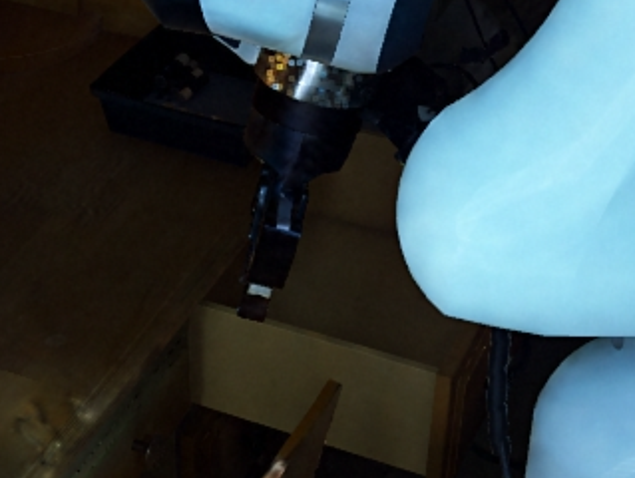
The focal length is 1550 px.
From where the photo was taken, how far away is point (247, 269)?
107.6cm

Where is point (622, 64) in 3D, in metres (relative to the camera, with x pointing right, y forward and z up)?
(0.118, 0.614, 0.068)

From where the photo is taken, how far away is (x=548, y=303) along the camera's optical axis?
657 mm

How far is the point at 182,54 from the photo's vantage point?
5.068 ft

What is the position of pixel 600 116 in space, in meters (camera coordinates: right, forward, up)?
(0.112, 0.622, 0.048)

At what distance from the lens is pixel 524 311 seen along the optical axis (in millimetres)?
664

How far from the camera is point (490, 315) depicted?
67.3 centimetres

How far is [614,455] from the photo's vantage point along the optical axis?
0.723 meters

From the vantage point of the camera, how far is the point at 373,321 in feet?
4.898

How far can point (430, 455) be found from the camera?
4.240 feet

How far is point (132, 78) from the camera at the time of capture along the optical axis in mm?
1482
